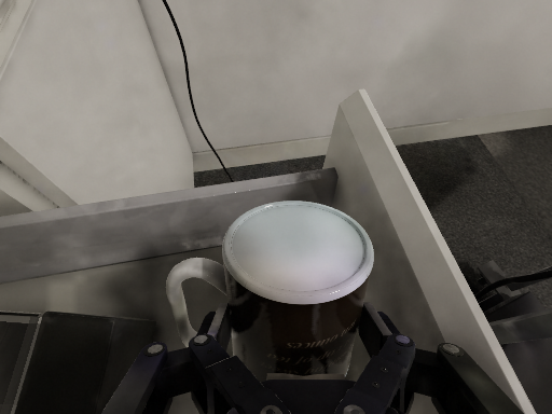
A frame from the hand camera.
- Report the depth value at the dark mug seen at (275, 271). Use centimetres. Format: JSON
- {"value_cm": 14.4}
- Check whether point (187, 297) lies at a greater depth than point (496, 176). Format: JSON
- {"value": false}
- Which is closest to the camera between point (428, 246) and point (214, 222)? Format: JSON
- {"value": "point (428, 246)"}
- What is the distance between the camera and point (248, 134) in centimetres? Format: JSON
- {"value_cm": 108.3}
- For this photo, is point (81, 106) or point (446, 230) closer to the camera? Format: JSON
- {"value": "point (81, 106)"}
